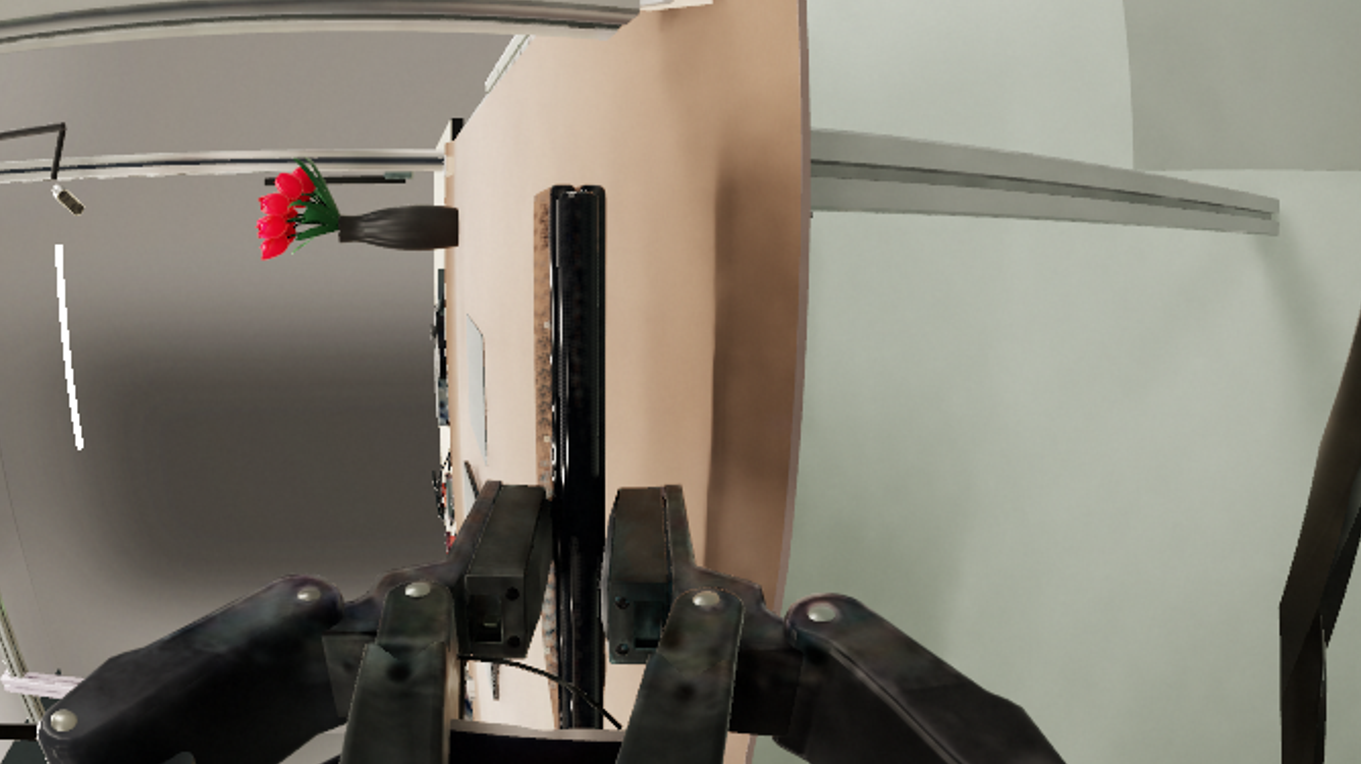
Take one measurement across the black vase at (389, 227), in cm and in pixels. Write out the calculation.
Physical size ~ 19.7 cm
Endpoints: (338, 227), (457, 227)
Size in pixels = 457 - 338 = 119 px
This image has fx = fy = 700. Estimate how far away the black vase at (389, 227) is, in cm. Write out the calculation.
Distance from the camera = focal length * physical size / size in pixels = 700 * 19.7 / 119 = 115.9 cm
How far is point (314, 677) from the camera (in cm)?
9.7
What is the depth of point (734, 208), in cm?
19.6
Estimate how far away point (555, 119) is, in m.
0.42
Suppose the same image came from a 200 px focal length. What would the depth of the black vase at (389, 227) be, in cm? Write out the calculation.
Distance from the camera = focal length * physical size / size in pixels = 200 * 19.7 / 119 = 33.1 cm
